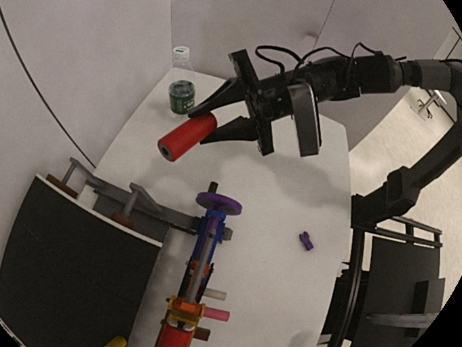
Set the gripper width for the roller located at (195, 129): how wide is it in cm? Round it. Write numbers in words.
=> Three centimetres.
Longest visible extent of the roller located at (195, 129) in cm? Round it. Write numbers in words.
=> Eight centimetres.
